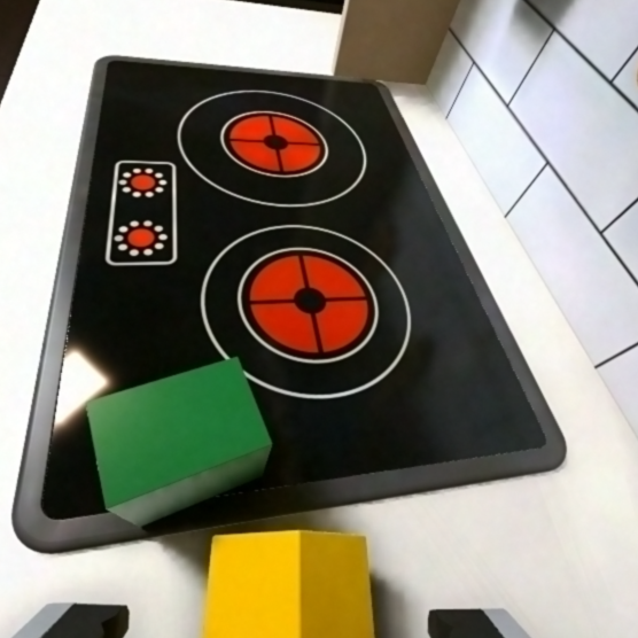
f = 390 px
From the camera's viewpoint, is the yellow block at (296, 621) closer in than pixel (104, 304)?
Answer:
Yes
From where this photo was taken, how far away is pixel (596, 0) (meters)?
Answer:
0.181 metres
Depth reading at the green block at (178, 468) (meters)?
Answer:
0.086 metres
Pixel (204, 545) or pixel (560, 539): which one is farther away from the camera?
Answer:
Pixel (560, 539)
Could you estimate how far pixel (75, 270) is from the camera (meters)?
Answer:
0.153 metres
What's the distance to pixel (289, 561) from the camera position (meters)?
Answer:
0.082 metres
